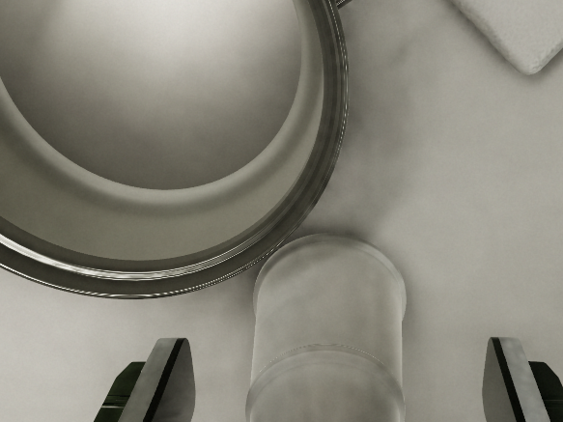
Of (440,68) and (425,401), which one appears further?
(425,401)

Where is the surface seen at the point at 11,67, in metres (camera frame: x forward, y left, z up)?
(0.171, 0.067, 0.036)

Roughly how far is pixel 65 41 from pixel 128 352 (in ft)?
0.314

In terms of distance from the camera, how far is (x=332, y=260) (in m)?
0.174

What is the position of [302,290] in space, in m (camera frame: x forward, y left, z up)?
(0.165, -0.006, -0.020)

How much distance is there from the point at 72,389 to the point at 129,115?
0.096 m

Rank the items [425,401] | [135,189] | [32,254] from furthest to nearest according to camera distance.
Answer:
[425,401], [135,189], [32,254]

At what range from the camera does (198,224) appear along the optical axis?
171mm

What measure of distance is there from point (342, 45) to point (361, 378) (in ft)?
0.231

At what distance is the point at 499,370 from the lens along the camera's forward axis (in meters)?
0.135

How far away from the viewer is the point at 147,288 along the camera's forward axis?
154mm

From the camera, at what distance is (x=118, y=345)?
0.207 m

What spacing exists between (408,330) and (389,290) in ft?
0.091

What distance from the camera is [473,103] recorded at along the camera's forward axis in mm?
164

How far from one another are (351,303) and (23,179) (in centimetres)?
8.8

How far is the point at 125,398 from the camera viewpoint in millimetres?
142

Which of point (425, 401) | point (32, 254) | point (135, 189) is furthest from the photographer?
point (425, 401)

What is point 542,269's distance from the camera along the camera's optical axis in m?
0.184

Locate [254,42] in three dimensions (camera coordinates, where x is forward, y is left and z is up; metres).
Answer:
(0.162, 0.006, 0.042)

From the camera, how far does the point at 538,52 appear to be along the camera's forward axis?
0.488 ft

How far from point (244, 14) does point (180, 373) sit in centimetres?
8.6

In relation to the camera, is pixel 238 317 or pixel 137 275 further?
pixel 238 317

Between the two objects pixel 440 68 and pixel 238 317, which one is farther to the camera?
pixel 238 317
